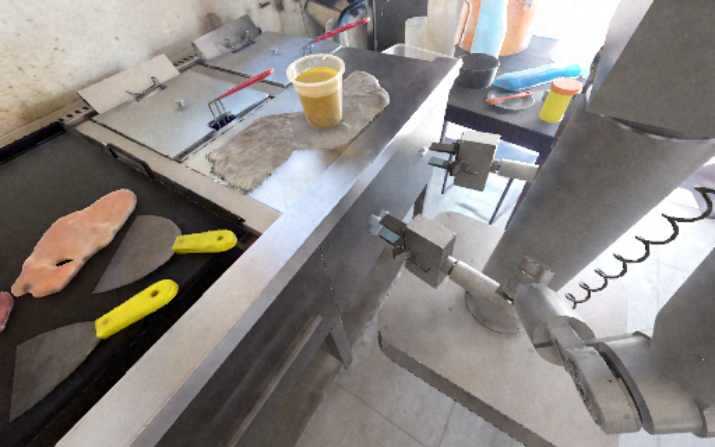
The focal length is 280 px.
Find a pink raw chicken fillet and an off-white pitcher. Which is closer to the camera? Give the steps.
Pink raw chicken fillet: pixel (106, 218), depth ≈ 47.8 cm
Off-white pitcher: pixel (439, 13), depth ≈ 94.8 cm
Compare the depths: 47.8 < 94.8
Closer to the camera: pink raw chicken fillet
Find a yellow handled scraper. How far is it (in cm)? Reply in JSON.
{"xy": [60, 356], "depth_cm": 34.7}
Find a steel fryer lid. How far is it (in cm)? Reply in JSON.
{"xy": [158, 125], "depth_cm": 66.1}
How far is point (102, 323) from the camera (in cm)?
36.1
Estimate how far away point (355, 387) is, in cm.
107.2
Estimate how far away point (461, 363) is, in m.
0.732
